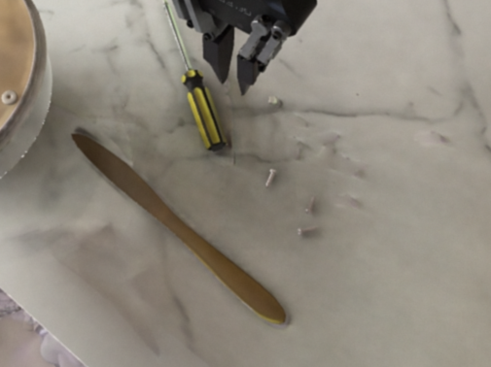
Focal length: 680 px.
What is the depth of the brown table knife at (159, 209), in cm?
52.6
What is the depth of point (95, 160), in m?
0.528
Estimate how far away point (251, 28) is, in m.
0.401
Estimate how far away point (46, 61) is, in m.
0.462
